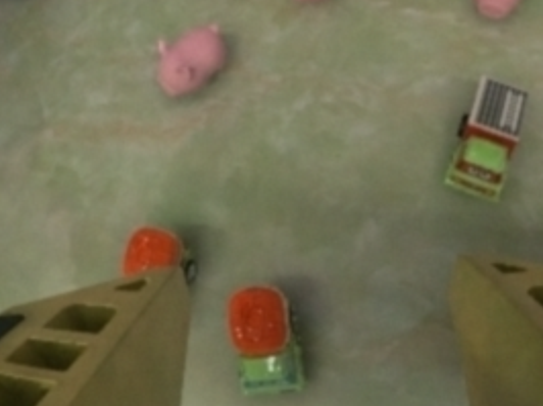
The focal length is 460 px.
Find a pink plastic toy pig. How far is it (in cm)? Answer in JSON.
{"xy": [188, 72], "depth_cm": 25.5}
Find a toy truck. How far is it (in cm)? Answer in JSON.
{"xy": [270, 358], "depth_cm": 17.9}
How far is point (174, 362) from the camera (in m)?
0.082
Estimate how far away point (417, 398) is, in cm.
18.7
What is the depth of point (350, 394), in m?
0.193
